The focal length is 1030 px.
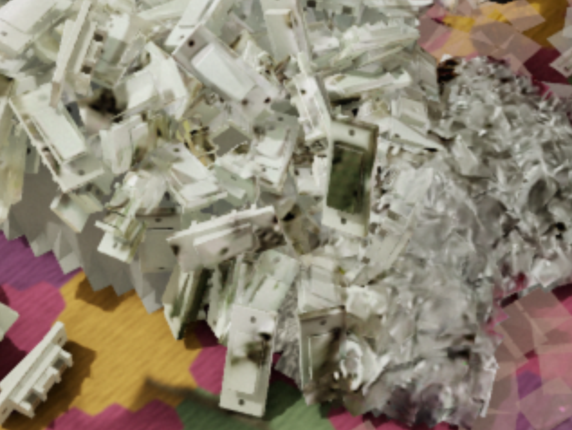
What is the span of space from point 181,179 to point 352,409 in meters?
0.145

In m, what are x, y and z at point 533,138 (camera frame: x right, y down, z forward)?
(0.142, -0.044, 0.585)

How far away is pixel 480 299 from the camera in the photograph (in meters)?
0.539

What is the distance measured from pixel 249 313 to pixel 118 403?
8.9 centimetres

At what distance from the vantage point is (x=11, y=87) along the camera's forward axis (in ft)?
1.749

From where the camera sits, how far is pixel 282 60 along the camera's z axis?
57.9cm

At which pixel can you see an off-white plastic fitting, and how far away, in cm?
(85, 56), 52.9 cm

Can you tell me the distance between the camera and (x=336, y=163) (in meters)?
0.472

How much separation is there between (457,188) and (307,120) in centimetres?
9.0

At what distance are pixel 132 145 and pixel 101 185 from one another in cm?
3.4

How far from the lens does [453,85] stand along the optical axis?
625 mm

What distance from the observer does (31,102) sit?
534 mm

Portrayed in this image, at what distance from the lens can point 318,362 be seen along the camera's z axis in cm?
52.2

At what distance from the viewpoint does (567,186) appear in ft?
1.899

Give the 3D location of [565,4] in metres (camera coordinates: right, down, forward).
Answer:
(0.187, -0.141, 0.674)
